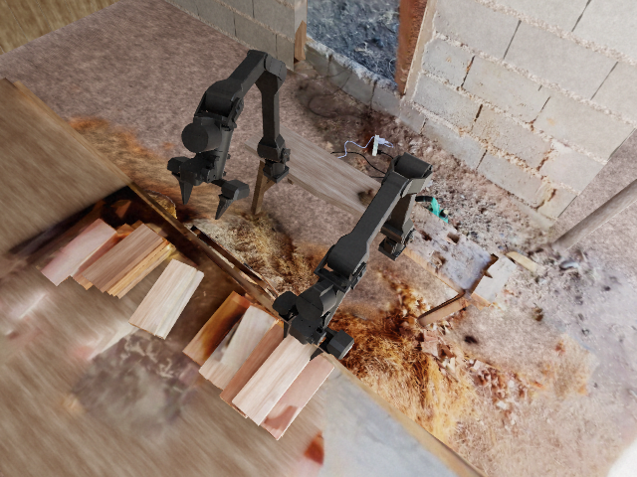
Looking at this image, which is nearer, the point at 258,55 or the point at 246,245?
the point at 258,55

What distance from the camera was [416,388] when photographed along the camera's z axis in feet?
5.33

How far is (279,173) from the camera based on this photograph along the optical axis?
1.35 meters

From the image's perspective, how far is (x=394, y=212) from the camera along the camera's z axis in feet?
3.39

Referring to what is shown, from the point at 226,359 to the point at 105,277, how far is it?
388 millimetres

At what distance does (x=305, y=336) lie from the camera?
804 millimetres

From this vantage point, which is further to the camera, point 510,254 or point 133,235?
point 510,254

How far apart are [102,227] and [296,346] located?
25.72 inches

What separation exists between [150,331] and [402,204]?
68.9 cm

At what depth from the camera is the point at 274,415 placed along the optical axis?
894 millimetres

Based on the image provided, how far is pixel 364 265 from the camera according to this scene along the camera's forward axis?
80.2cm

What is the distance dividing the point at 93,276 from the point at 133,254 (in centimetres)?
10.8

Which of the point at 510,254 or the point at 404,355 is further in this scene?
the point at 510,254

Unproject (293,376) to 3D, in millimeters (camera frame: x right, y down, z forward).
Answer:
(-54, 294, 888)

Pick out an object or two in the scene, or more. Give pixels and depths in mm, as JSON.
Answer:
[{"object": "long wooden beam", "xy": [256, 279], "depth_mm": 1165}]

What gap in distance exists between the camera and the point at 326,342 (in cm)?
87.5

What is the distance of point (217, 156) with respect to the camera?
88.4 cm

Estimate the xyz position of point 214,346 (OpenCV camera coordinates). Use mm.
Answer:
(-260, 270, 1040)
